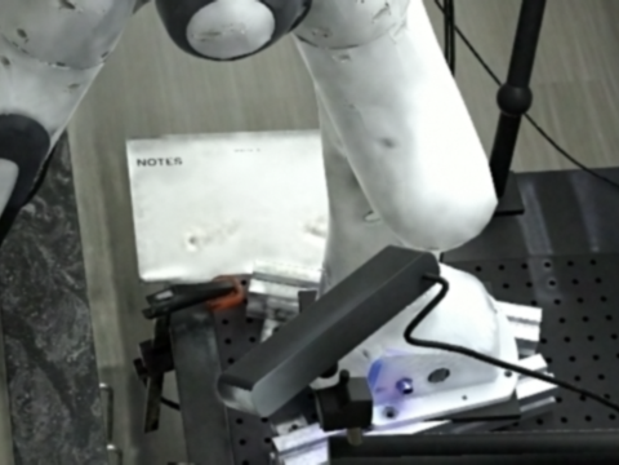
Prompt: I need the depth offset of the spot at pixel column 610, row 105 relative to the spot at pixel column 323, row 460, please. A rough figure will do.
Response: The gap is 5 ft.

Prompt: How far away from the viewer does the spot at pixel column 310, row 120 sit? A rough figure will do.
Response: 12 ft or so.

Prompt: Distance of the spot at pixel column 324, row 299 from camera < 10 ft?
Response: yes

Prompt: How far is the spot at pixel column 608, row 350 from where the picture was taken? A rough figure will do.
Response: About 8 ft from the camera.

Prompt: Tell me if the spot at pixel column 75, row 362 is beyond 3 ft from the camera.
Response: yes

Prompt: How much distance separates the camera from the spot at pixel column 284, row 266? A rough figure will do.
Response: The depth is 8 ft.

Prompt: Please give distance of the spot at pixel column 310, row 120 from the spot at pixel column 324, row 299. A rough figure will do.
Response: The distance is about 7 ft.

